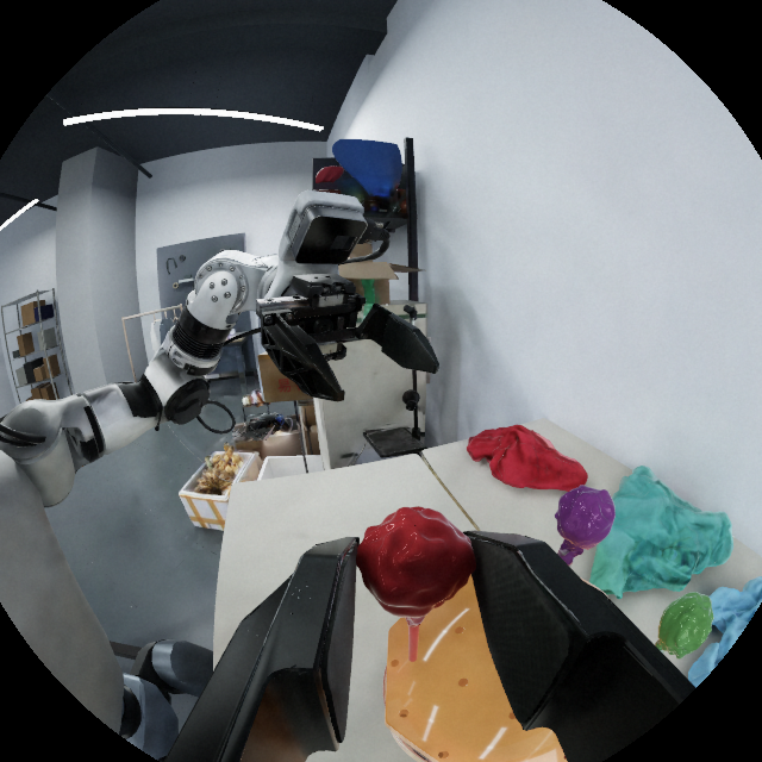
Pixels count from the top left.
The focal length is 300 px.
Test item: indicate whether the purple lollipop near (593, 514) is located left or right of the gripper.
Right.
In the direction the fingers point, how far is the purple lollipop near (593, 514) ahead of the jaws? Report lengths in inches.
0.6 in.
